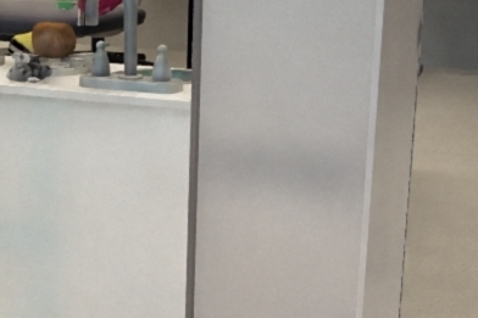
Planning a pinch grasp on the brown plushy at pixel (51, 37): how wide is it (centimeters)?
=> 7
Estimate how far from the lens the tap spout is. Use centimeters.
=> 163
